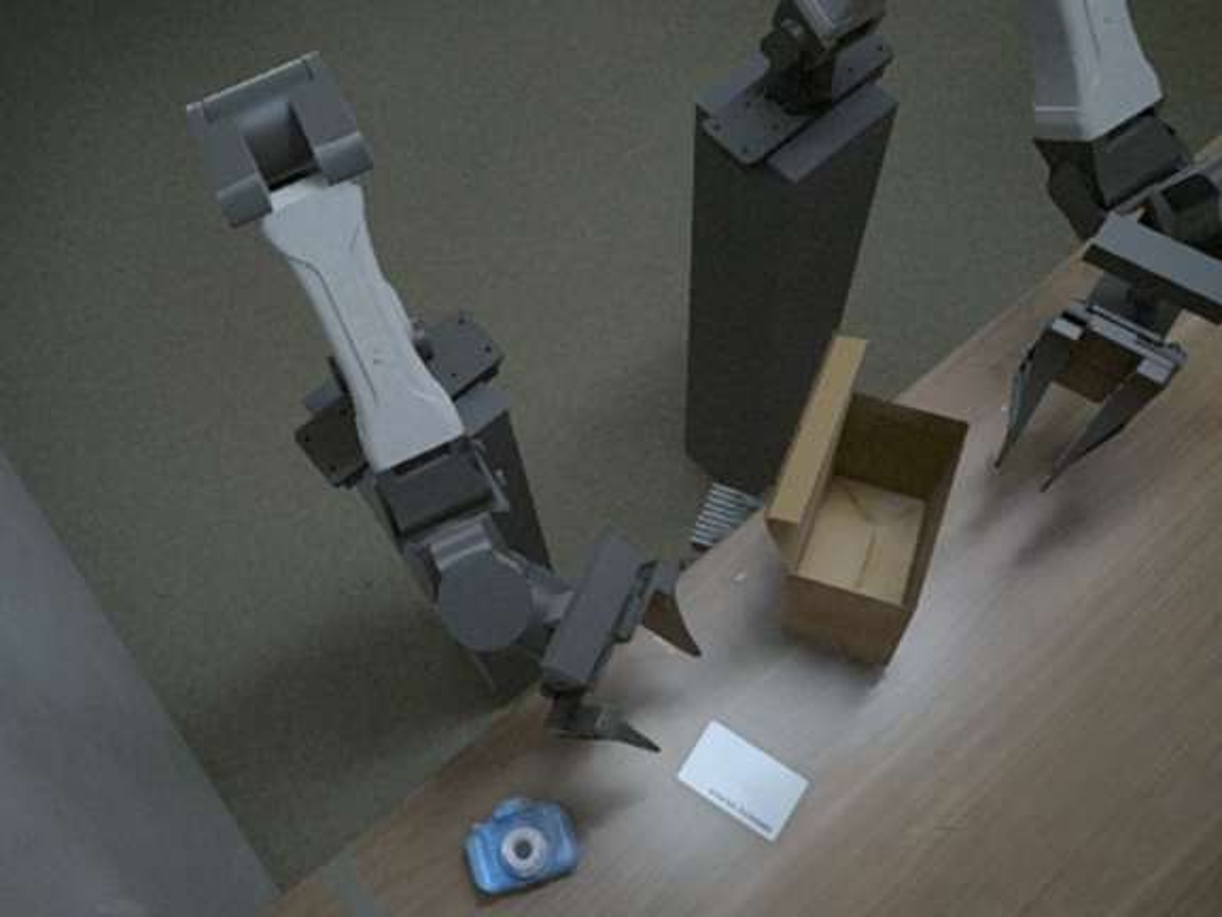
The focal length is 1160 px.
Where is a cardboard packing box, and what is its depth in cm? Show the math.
Location: (868, 578)
Edge pixels: (813, 642), (893, 403)
Size in pixels = sqrt((893 - 813)^2 + (642 - 403)^2) = 252 px
True size: about 19.9 cm
Depth = focal length * true size / size in pixels = 1160 * 19.9 / 252 = 91.6 cm
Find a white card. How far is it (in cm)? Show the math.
Location: (739, 767)
Edge pixels: (693, 747), (790, 812)
Size in pixels = sqrt((790 - 693)^2 + (812 - 747)^2) = 117 px
True size: about 8.6 cm
Depth = focal length * true size / size in pixels = 1160 * 8.6 / 117 = 85.3 cm
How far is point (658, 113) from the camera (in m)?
2.259
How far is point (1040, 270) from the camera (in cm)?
201.1
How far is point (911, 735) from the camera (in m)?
0.905
